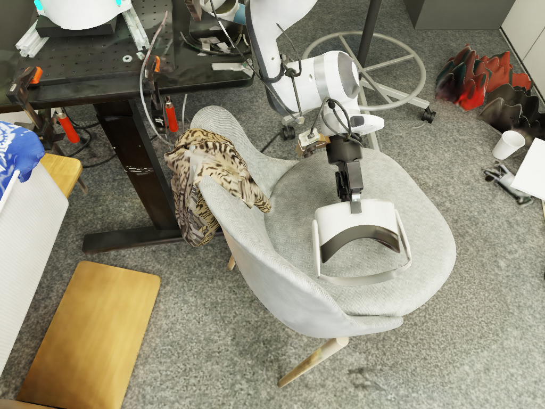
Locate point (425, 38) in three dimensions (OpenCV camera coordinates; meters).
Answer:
(0.863, -0.935, 2.148)

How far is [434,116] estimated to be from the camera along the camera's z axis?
174.0 cm

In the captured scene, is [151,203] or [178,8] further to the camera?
[151,203]

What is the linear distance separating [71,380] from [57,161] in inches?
29.08

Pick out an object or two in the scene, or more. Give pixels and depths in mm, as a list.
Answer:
- headset (347,227): 777 mm
- animal print cloth (209,151): 596 mm
- clamp (157,106): 742 mm
- side table (86,326): 1228 mm

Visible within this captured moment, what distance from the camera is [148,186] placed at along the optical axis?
3.681 feet

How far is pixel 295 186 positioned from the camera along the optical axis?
0.99m

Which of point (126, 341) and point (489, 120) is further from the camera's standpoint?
point (489, 120)

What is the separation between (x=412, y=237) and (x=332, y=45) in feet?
5.03

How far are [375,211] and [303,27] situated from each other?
173.8 centimetres

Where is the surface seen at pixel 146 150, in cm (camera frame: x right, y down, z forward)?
(-32.7, -14.0, 98.9)

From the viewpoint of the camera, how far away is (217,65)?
2.513 ft

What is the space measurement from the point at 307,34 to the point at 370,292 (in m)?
1.74

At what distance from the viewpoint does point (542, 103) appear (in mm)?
1880

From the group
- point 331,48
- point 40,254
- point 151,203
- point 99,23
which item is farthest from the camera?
point 331,48

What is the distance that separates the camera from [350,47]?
6.862 ft

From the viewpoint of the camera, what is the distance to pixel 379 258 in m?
0.87

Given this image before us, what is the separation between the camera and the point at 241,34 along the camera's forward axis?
2.669ft
